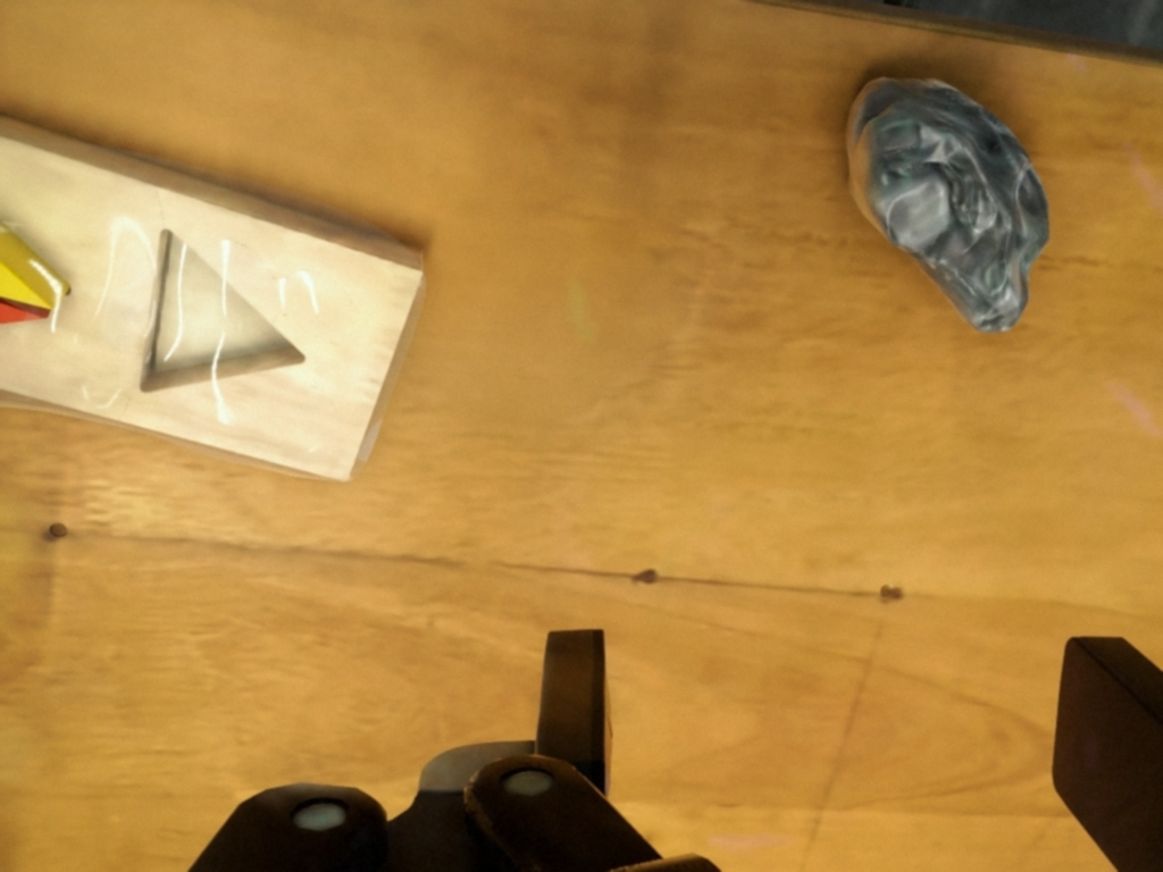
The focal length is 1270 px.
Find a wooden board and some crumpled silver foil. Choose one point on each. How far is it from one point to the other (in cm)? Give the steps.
Wooden board: pixel (191, 329), depth ≈ 26.4 cm
Crumpled silver foil: pixel (939, 212), depth ≈ 25.7 cm
Offset in the image plane ≈ 15.5 cm
Depth offset = 26.4 - 25.7 = 0.7 cm
Straight-line distance = sqrt(offset in the image plane^2 + depth offset^2) = sqrt(15.5^2 + 0.7^2) = 15.5 cm
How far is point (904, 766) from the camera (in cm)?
37.0
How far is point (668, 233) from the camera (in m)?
0.29
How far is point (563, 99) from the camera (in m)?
0.27
